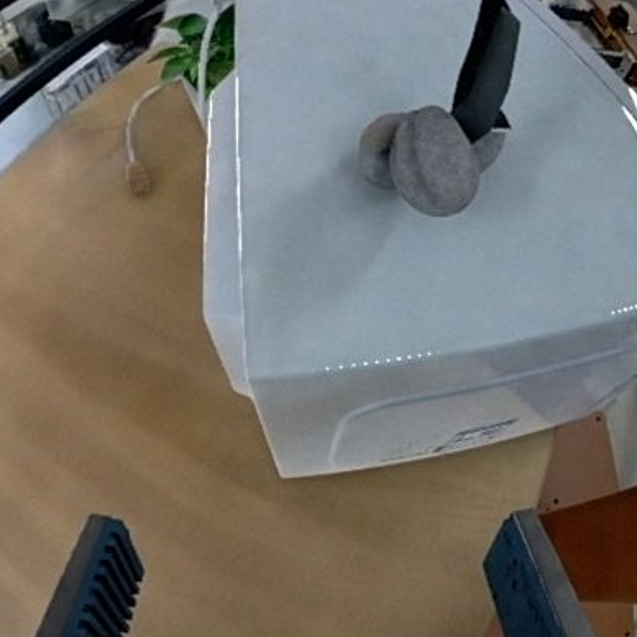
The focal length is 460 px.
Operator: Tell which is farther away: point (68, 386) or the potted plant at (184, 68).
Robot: The potted plant at (184, 68)
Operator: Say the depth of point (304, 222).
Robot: 203 millimeters
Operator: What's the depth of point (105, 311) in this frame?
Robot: 476 millimeters
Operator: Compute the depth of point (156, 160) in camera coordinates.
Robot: 590 millimeters
